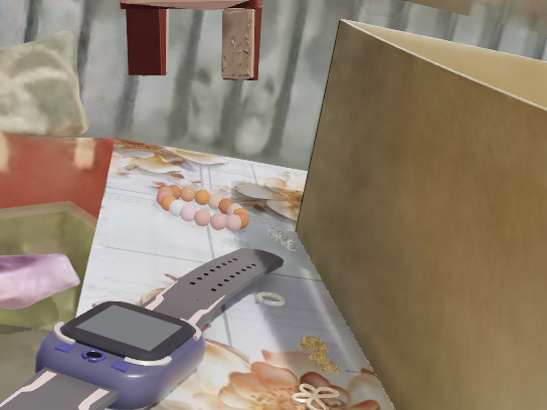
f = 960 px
Judging by eye, the small gold earring at pixel <312, 342> is 37.2cm from the camera.
The direct distance between the spot at <522, 393> and the pastel bead bracelet at pixel <240, 217> works out to 28.6cm.
The small gold earring at pixel <312, 342> and the spot at <124, 406> sit about 10.1cm from each other.
Between the spot at <124, 406> and the pastel bead bracelet at pixel <240, 217>, the more distant from the lens is the pastel bead bracelet at pixel <240, 217>.
The Euclidean distance from the spot at <468, 338> to the spot at <82, 244> measures 124.9cm.
From the viewpoint of this photo, the spot at <223, 257> is 42.5cm away.
Of the spot at <522, 393> and the spot at <448, 393>, the shallower in depth is the spot at <522, 393>.
